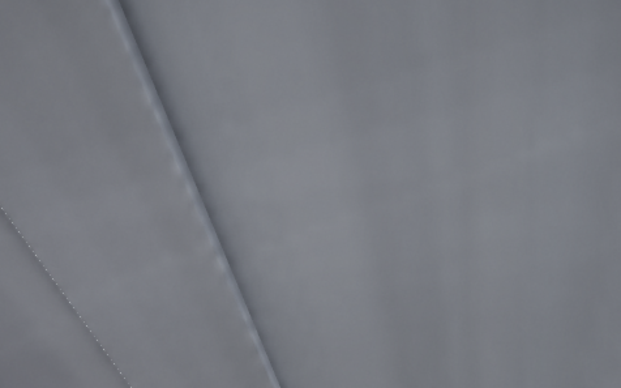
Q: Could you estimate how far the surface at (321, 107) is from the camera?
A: I'd say 0.256 m.
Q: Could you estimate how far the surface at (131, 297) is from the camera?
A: I'd say 0.352 m.
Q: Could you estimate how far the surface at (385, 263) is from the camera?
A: I'd say 0.317 m.
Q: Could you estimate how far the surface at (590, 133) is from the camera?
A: I'd say 0.250 m.
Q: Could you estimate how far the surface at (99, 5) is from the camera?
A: I'd say 0.226 m.
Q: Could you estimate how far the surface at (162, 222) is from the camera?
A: I'd say 0.304 m.
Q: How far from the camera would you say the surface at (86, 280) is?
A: It's 0.345 m away.
